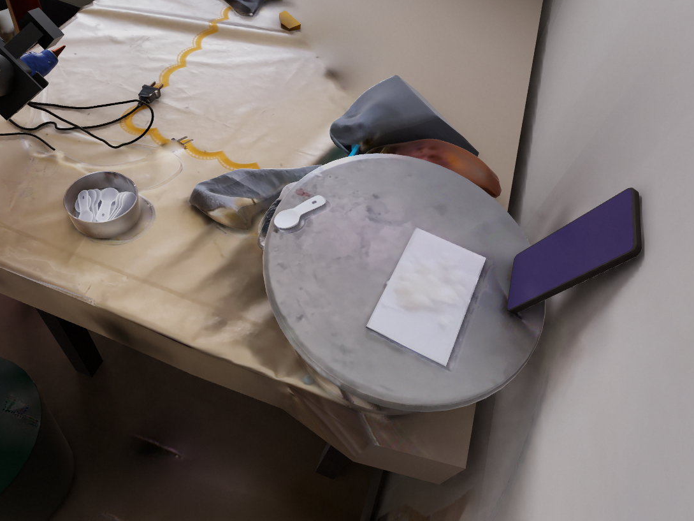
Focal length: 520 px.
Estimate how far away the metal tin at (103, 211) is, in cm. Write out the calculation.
Actual size ~ 10.2 cm
Opposite edges: (94, 172), (110, 237)
Apparent size = sqrt((110 - 94)**2 + (237 - 172)**2) = 67 px
Depth = focal length * actual size / apparent size = 520 * 10.2 / 67 = 79.2 cm
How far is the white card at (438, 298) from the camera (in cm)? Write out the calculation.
Actual size ~ 9.1 cm
Opposite edges: (391, 275), (465, 312)
Apparent size = sqrt((465 - 391)**2 + (312 - 275)**2) = 83 px
Depth = focal length * actual size / apparent size = 520 * 9.1 / 83 = 57.0 cm
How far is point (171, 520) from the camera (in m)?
1.213
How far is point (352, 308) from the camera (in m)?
0.564
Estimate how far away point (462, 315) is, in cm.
57.6
